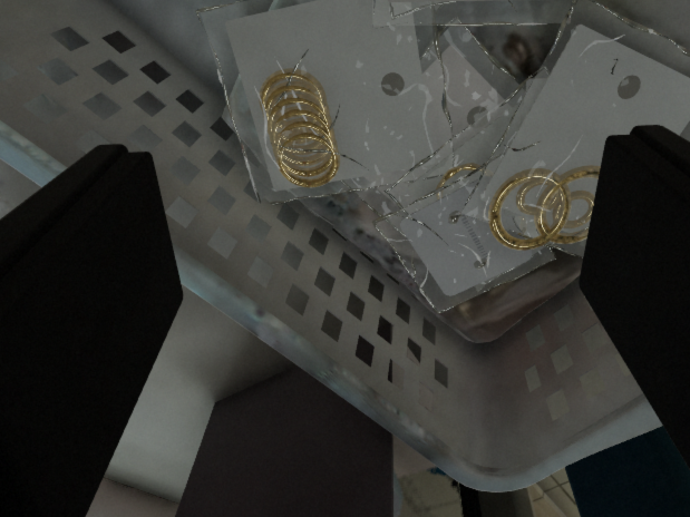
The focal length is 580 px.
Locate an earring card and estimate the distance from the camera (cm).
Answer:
(476, 153), 18.2 cm

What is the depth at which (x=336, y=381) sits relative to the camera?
180mm

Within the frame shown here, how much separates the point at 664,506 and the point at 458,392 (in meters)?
0.425

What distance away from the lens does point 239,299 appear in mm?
167

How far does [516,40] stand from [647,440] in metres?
0.524

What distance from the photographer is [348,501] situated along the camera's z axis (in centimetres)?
18.8

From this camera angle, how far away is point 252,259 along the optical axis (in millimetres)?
179

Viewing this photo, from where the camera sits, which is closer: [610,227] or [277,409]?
[610,227]

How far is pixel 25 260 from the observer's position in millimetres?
50

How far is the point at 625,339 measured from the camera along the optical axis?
6.8 centimetres

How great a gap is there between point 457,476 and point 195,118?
5.89 inches

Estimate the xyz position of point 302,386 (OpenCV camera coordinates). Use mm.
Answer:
(-19, 56, 256)

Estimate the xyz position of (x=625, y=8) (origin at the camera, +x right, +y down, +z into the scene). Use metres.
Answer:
(0.079, -0.070, 0.164)

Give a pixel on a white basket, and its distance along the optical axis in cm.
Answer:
[482, 396], 21.9 cm

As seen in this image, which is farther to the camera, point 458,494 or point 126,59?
point 458,494

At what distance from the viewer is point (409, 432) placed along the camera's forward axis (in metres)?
0.190

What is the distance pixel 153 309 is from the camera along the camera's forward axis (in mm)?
72

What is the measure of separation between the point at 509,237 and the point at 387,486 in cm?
8.9

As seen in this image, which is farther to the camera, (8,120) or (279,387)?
(279,387)
